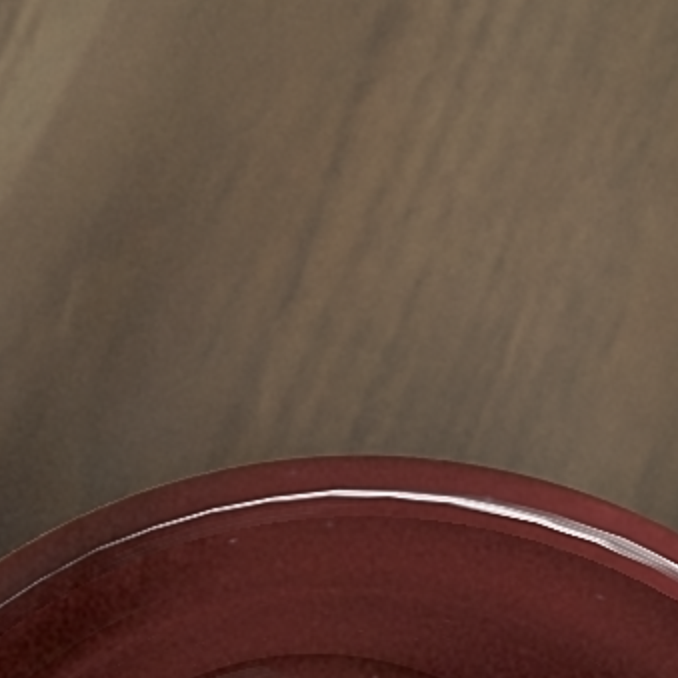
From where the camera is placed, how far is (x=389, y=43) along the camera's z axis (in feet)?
0.631

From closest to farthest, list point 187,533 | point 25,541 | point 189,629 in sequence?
point 187,533
point 189,629
point 25,541

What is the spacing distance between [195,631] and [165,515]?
0.027m

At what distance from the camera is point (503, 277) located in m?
0.182

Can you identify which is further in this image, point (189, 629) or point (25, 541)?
point (25, 541)

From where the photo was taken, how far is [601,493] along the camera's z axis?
0.570ft

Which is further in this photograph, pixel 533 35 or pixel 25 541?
pixel 533 35

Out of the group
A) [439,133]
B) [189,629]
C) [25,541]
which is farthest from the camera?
[439,133]

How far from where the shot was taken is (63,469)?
0.170m

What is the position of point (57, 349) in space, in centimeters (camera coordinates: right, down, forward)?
(-3.7, 0.1, 17.5)

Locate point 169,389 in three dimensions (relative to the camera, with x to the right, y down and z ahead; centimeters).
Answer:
(-2.2, 0.6, 17.4)

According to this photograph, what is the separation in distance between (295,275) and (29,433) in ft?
0.133

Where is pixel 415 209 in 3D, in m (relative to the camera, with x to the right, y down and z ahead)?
(0.010, -0.017, 0.184)

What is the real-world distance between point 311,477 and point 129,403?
8.7 cm

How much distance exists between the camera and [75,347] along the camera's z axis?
17.5 centimetres

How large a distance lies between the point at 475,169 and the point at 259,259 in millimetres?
32

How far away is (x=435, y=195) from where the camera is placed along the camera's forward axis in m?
0.185

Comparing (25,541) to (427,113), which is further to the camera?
(427,113)

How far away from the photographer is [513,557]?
0.322 ft

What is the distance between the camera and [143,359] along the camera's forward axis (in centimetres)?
17.5

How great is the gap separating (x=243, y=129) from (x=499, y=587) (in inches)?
3.97

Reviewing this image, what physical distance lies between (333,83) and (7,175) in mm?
47

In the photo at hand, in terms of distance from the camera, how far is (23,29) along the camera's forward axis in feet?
0.622
